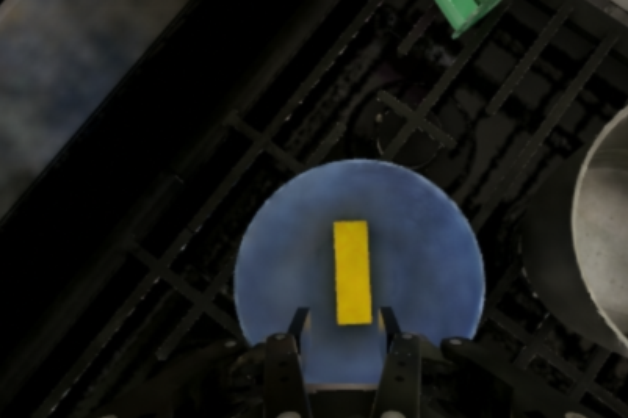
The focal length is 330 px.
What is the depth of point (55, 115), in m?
0.201
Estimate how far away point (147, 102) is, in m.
0.268
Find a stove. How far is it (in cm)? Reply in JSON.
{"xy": [113, 255], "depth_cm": 29.2}
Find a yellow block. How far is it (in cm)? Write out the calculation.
Position in the image: (354, 282)
Endpoints: (350, 221), (354, 323)
Span in the image = √((354 - 350)² + (323 - 221)²) = 102 px
Actual span ≈ 8.1 cm
Distance = focal length · actual span / span in the image = 330 · 8.1 / 102 = 26.2 cm
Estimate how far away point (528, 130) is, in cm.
36.5
